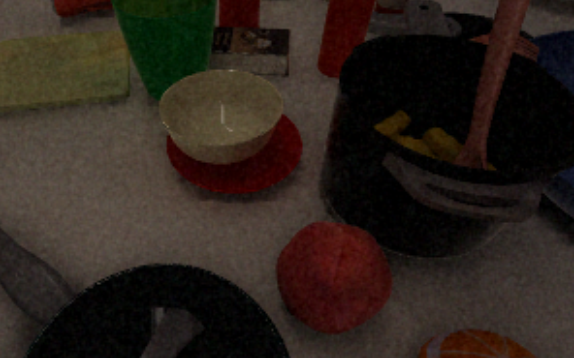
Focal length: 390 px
What is the distance between the camera and the reddish-brown utensil near (507, 22)? 0.233 metres.
What's the camera's distance to the pinkish red toy fruit near (336, 295)? 0.170 metres.
Who is nearer to the camera, the small cream bowl near (229, 117) or the small pan near (28, 283)? The small pan.
So how far away from us is the yellow green slab near (33, 84) in this picture? 0.297 metres.
0.07 metres: is the spot at pixel (66, 324) farther than that from the camera? Yes.
How far does the reddish-brown utensil near (507, 22) sit from the yellow green slab near (33, 84)? 0.336 metres.
How far does the spot at pixel (375, 72) lie from the point of view of this shot? 0.258 metres.
How far off is the spot at pixel (78, 184) from whoever took this picture? 0.244 metres.
